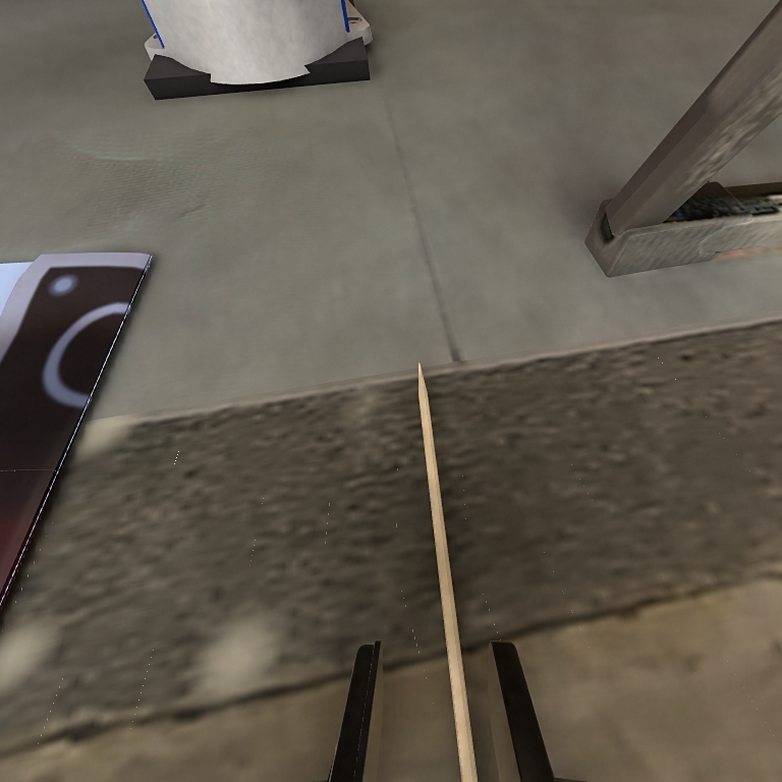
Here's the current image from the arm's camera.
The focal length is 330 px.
how far in front of the tool tip is the thin wooden skewer at [440, 543], along the approach
A: 1.4 centimeters
B: 2.7 centimeters
Answer: B
Would the tool's pointing direction hit within 4 centimeters of the thin wooden skewer at [440, 543]?
A: Yes
B: No
Answer: A
